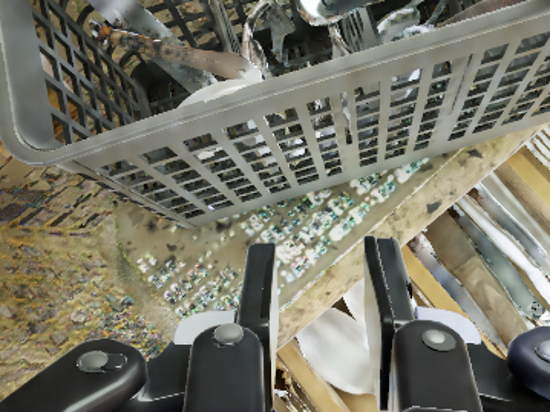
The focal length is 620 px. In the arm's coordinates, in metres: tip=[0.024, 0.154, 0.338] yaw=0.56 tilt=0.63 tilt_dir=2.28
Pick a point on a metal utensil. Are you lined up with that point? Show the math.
Metal utensil: at (324, 5)
Where the gripper would land, going straight down: (353, 310)
Gap right in the image: about -0.002 m
Gap up in the image: about 0.095 m
Image right, in the arm's axes = (cos(yaw), sin(yaw)) = (cos(0.56), sin(0.56)) = (0.847, 0.531)
Image up, in the arm's axes = (-sin(yaw), cos(yaw)) = (-0.531, 0.847)
Move = gap right * image right + gap up * image up = -0.002 * (0.847, 0.531) + 0.095 * (-0.531, 0.847) = (-0.052, 0.079) m
Target = tip + move = (0.024, 0.154) + (-0.052, 0.079) = (-0.028, 0.233) m
Distance to move = sqrt((-0.052)^2 + 0.079^2) = 0.095 m
Lined up (within 0.02 m)? 0.095 >= 0.02, so no
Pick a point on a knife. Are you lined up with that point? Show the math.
Knife: at (486, 291)
Where the gripper would land, going straight down: (353, 310)
Gap right in the image: about 0.083 m
Gap up in the image: about 0.010 m
Image right, in the arm's axes = (cos(yaw), sin(yaw)) = (cos(0.56), sin(0.56)) = (0.847, 0.531)
Image up, in the arm's axes = (-sin(yaw), cos(yaw)) = (-0.531, 0.847)
Move = gap right * image right + gap up * image up = 0.083 * (0.847, 0.531) + 0.010 * (-0.531, 0.847) = (0.065, 0.053) m
Target = tip + move = (0.024, 0.154) + (0.065, 0.053) = (0.089, 0.207) m
Distance to move = sqrt(0.065^2 + 0.053^2) = 0.084 m
Lined up (within 0.02 m)? 0.084 >= 0.02, so no
